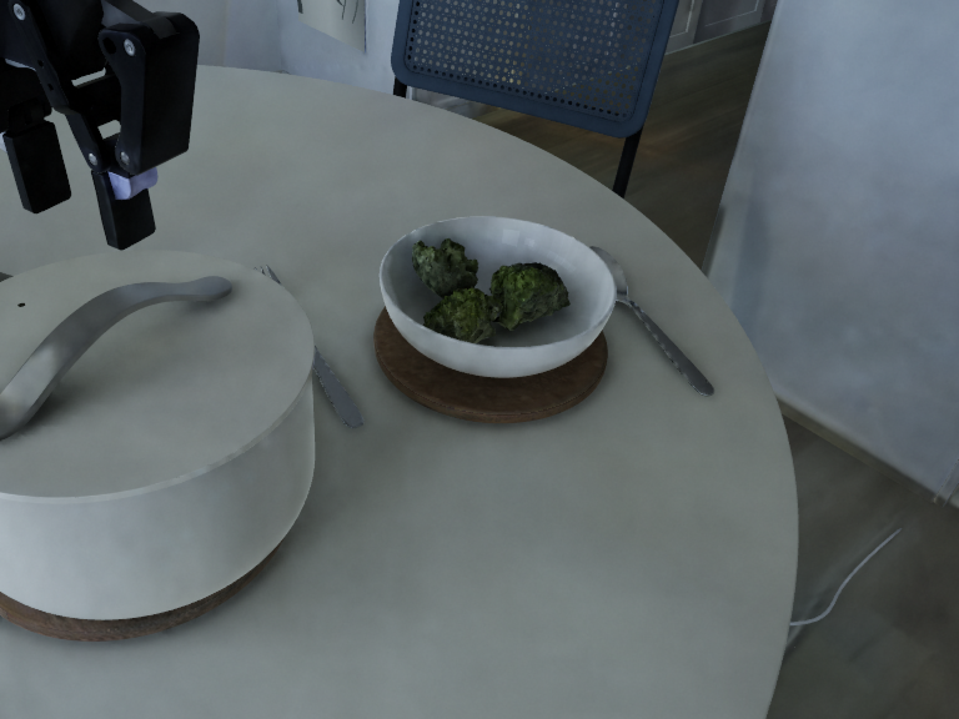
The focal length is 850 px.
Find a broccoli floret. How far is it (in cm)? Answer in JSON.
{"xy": [435, 266], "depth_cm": 63.6}
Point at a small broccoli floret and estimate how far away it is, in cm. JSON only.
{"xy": [521, 290], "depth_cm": 63.1}
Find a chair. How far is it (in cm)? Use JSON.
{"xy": [508, 99], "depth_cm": 145.2}
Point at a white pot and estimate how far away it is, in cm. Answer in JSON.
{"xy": [71, 549], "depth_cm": 38.7}
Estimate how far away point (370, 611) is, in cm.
47.8
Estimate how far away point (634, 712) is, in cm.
44.3
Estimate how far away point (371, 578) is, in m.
0.495
